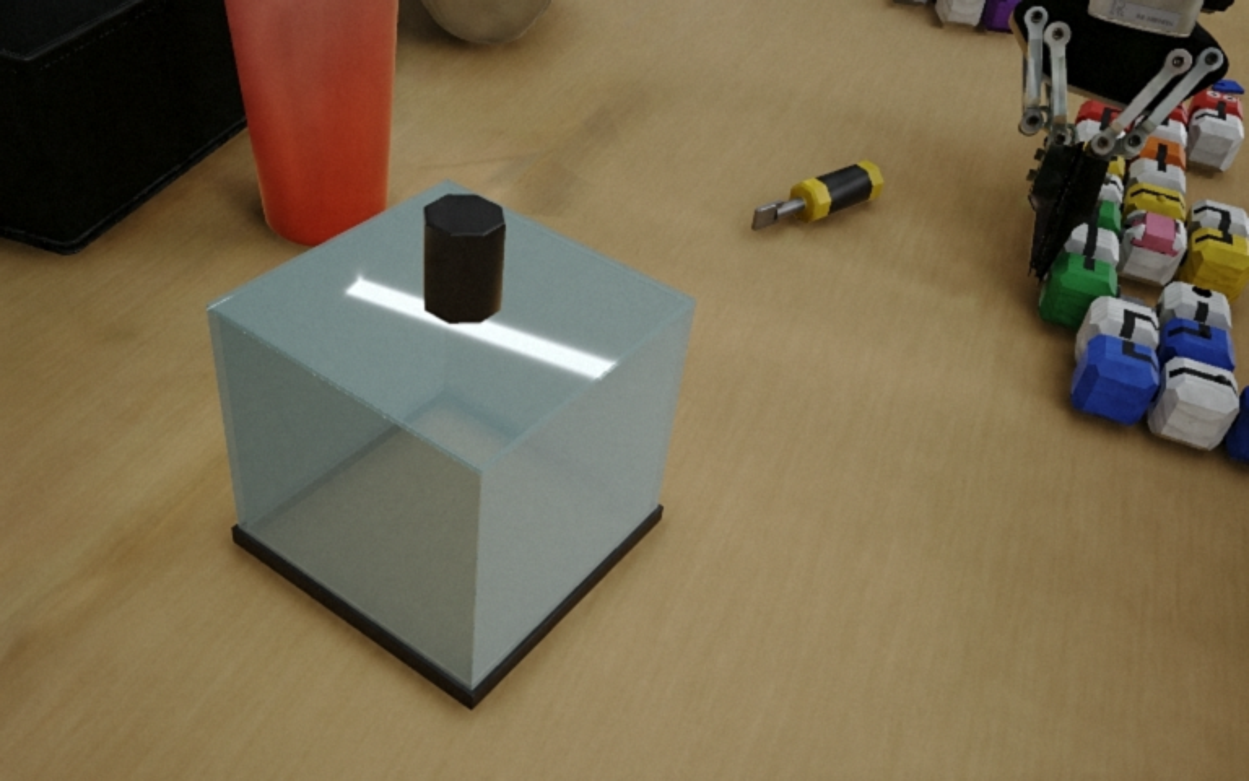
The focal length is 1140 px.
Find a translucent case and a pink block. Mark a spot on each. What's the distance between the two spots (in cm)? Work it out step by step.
Translucent case: at (472, 445), depth ≈ 28.6 cm
Pink block: at (1158, 233), depth ≈ 55.7 cm
Gap across the image ≈ 31.3 cm
Depth gap = 55.7 − 28.6 = 27.1 cm
Total distance = √(gap across the image² + depth gap²) = √(31.3² + 27.1²) = 41.4 cm
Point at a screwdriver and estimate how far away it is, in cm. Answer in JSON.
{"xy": [826, 200], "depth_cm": 57.4}
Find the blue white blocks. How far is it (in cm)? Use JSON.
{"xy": [1140, 358], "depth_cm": 47.0}
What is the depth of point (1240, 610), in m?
0.408
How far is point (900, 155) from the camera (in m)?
0.656
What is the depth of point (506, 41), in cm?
70.8
